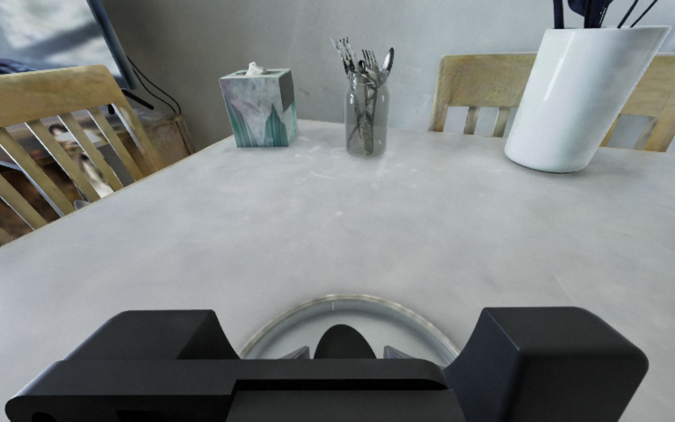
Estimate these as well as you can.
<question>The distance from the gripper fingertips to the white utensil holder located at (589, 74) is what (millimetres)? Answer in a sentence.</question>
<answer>The straight-line distance between the gripper tips and the white utensil holder located at (589, 74) is 431 millimetres.</answer>
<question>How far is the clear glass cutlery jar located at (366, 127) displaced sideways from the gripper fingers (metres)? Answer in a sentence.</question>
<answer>The off-center distance of the clear glass cutlery jar located at (366, 127) from the gripper centerline is 0.039 metres to the right.</answer>
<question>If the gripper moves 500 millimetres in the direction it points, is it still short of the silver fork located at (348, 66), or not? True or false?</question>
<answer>False</answer>
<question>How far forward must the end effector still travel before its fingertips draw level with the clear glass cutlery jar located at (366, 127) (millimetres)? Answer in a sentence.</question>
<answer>Along the tool axis, the clear glass cutlery jar located at (366, 127) sits beyond the tool tip by 341 millimetres.</answer>
